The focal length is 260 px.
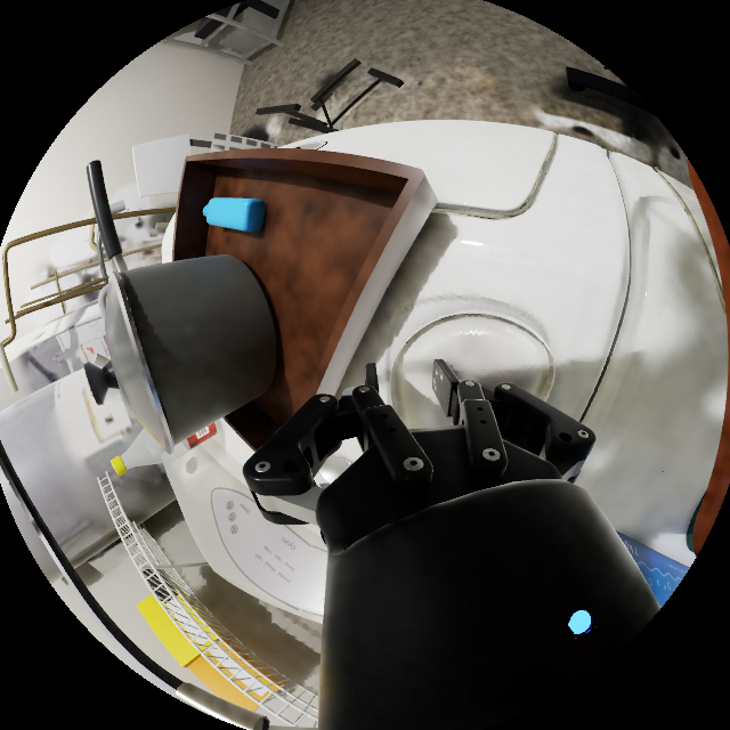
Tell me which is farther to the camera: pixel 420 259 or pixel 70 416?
pixel 70 416

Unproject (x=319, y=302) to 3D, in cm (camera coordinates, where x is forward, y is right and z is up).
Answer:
(21.5, -3.8, 5.2)

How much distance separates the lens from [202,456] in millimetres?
480

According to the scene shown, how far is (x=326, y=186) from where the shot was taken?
0.172 meters

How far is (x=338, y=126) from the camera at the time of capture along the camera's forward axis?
1015 millimetres

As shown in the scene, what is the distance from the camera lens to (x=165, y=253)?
0.375 metres

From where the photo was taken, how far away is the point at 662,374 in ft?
0.315

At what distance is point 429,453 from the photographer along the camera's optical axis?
0.085 metres

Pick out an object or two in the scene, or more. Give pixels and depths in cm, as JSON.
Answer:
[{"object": "grey pot", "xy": [183, 301], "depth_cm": 17.1}]

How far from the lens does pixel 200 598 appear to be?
1.379 ft

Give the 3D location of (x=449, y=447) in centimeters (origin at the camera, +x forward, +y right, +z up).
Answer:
(8.7, 3.0, -2.9)

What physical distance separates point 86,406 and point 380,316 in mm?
700

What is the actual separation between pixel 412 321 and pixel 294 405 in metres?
0.165

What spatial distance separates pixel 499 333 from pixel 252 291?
0.210 m

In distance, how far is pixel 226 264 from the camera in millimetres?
223

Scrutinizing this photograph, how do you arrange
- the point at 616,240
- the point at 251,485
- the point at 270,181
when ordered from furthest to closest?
the point at 270,181, the point at 616,240, the point at 251,485

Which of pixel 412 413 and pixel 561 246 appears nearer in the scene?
pixel 561 246

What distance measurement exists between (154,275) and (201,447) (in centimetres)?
46.5
